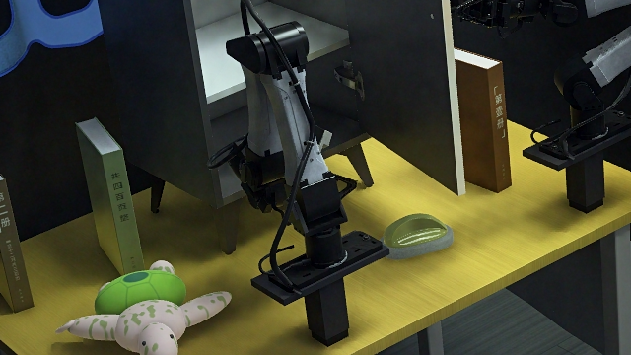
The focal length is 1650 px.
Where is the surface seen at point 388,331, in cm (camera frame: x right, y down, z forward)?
(12.6, 26.5, 282.9)

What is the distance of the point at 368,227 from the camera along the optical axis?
3166 mm

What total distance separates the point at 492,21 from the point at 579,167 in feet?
1.271

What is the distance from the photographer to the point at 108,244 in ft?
10.287

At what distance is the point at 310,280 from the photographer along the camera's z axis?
8.891 feet

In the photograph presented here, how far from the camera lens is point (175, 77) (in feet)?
9.822

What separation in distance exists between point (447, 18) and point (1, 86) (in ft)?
3.073

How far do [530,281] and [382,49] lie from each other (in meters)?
1.391

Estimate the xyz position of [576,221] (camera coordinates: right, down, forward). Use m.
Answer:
(0.490, 0.082, 3.093)

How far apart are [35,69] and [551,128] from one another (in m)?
1.405

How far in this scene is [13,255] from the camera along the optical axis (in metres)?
2.989

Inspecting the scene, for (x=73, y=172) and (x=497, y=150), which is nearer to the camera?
(x=497, y=150)

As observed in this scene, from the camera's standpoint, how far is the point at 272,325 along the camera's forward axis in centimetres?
289.0

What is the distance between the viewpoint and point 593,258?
13.384 ft

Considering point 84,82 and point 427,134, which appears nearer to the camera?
point 427,134

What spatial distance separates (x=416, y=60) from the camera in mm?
2929
